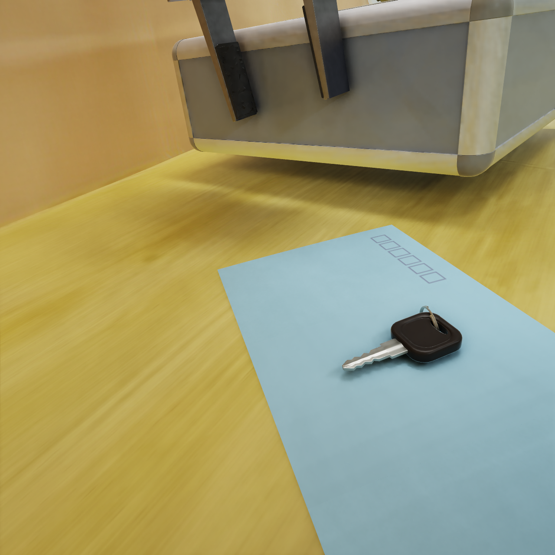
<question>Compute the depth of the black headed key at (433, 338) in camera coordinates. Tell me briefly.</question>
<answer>Estimated at 15.2 centimetres.</answer>
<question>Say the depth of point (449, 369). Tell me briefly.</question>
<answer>Its depth is about 14.6 centimetres.</answer>
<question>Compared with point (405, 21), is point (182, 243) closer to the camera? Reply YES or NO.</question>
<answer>NO</answer>
